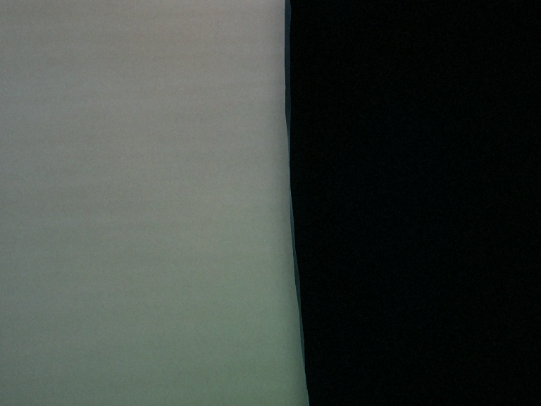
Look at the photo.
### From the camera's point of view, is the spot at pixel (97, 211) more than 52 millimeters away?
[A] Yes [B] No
[A] Yes

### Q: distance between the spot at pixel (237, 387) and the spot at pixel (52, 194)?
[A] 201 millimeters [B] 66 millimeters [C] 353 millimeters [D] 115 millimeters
[B] 66 millimeters

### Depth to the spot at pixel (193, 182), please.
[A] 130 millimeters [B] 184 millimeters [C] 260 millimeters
[A] 130 millimeters

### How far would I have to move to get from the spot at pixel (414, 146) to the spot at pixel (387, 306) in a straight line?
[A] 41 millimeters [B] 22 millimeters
[A] 41 millimeters

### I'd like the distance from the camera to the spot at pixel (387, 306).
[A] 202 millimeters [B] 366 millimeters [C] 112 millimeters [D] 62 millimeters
[C] 112 millimeters

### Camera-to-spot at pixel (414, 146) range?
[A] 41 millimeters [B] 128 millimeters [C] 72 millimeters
[B] 128 millimeters

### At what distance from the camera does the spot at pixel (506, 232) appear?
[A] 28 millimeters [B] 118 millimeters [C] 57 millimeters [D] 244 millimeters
[B] 118 millimeters

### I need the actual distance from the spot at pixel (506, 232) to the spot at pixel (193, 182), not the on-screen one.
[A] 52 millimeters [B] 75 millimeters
[B] 75 millimeters

